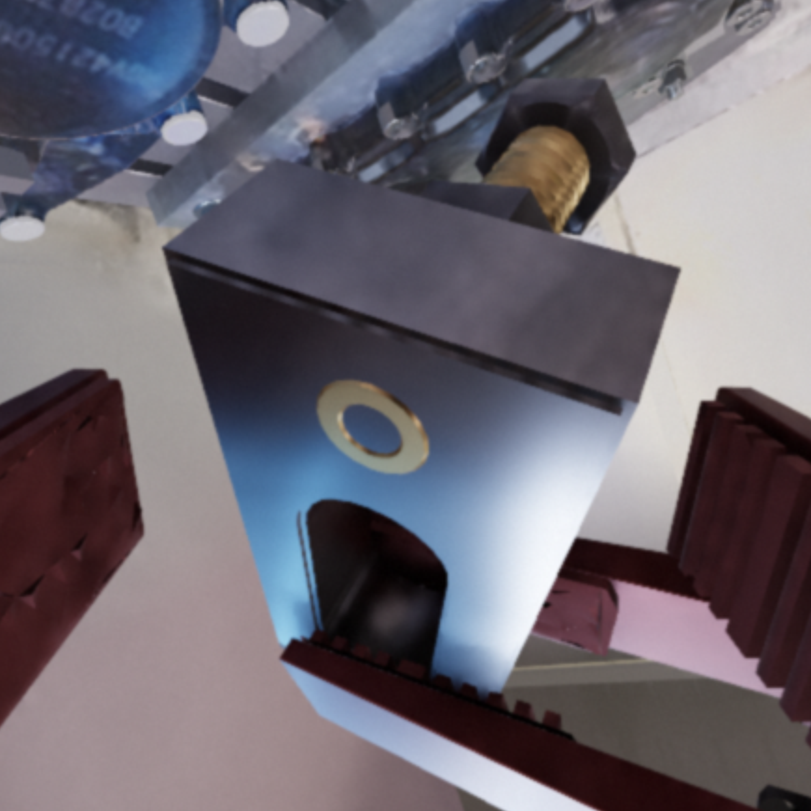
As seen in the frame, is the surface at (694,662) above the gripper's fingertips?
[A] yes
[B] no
B
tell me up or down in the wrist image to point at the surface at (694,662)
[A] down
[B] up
A
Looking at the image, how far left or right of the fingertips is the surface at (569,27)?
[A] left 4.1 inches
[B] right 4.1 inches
B
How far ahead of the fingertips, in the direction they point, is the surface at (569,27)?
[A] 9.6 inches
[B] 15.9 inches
B
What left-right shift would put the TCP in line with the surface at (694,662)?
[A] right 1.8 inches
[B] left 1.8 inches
A
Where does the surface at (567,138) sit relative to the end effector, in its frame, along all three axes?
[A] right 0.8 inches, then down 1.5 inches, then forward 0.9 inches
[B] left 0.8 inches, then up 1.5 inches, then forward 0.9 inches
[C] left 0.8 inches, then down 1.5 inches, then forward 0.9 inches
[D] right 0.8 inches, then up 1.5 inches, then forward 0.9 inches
D
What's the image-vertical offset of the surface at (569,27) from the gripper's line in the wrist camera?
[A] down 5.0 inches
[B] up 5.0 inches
B
